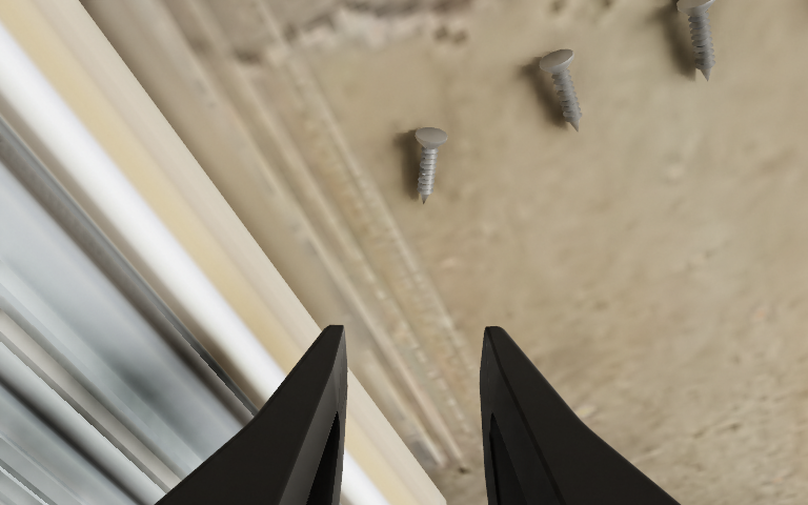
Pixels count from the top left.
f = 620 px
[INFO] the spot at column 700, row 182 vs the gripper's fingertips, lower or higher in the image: Higher
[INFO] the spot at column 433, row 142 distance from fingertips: 0.053 metres
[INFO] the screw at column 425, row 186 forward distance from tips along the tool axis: 0.052 metres
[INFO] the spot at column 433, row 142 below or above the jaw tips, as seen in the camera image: Above
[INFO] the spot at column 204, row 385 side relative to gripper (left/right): Left
